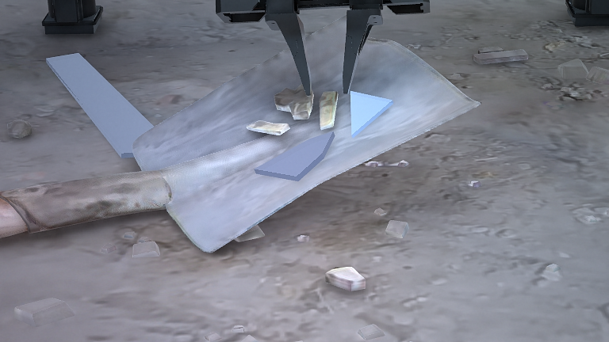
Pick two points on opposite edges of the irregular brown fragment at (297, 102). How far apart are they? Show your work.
Physical size ≈ 3.5 cm
Endpoints: (276, 108), (313, 99)
Size in the image = √((313 - 276)² + (108 - 99)²) = 38 px
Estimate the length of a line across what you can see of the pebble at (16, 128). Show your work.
Physical size ≈ 2.3 cm
Endpoints: (8, 129), (31, 127)
Size in the image = √((31 - 8)² + (129 - 127)²) = 23 px
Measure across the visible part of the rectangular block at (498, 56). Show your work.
Physical size ≈ 6.1 cm
Endpoints: (472, 59), (527, 54)
Size in the image = √((527 - 472)² + (59 - 54)²) = 55 px
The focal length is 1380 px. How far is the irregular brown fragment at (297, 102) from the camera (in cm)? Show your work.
Distance = focal length × physical size / size in the image = 1380 × 3.5 / 38 = 127.1 cm
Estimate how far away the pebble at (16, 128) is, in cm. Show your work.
Distance = focal length × physical size / size in the image = 1380 × 2.3 / 23 = 138.0 cm
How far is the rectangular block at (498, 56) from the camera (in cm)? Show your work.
Distance = focal length × physical size / size in the image = 1380 × 6.1 / 55 = 153.1 cm
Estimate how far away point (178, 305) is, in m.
1.041
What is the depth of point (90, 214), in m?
1.159
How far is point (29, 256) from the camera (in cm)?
112.2
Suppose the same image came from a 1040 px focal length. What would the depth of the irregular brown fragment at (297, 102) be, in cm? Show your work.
Distance = focal length × physical size / size in the image = 1040 × 3.5 / 38 = 95.8 cm
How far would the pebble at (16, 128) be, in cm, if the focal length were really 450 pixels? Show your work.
Distance = focal length × physical size / size in the image = 450 × 2.3 / 23 = 45.0 cm
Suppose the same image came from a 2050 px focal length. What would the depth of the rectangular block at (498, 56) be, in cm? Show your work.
Distance = focal length × physical size / size in the image = 2050 × 6.1 / 55 = 227.4 cm
